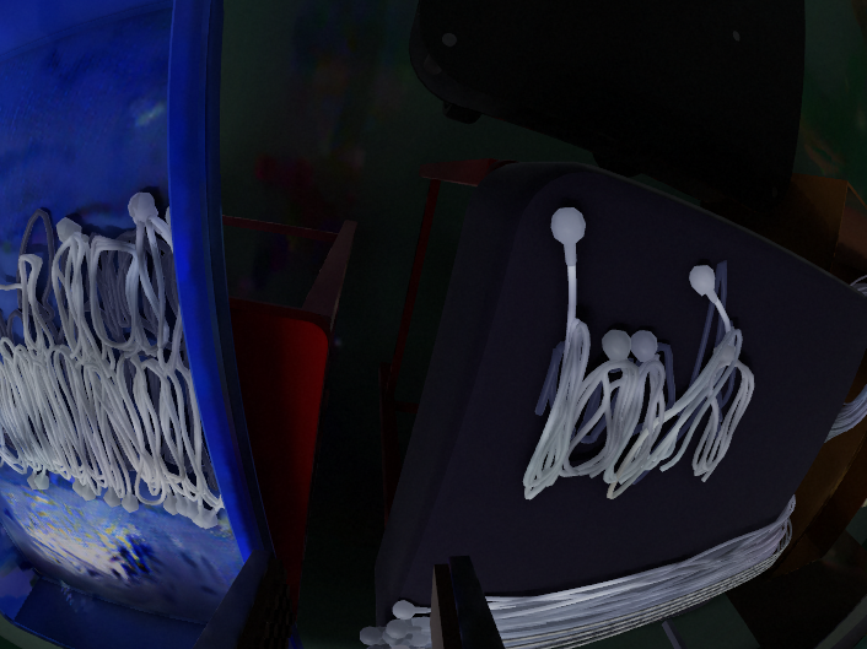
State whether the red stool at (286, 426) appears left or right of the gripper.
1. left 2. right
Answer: 1.
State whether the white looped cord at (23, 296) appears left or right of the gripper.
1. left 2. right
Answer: 1.
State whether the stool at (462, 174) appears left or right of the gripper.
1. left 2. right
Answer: 2.
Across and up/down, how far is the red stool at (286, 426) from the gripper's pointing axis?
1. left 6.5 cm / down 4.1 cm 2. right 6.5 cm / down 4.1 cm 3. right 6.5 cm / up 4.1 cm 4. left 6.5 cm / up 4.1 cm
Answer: 1.
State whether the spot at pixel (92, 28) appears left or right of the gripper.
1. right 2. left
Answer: 2.
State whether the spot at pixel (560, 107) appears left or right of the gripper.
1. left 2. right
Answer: 2.
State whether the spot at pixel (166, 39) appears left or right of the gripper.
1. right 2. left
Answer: 2.
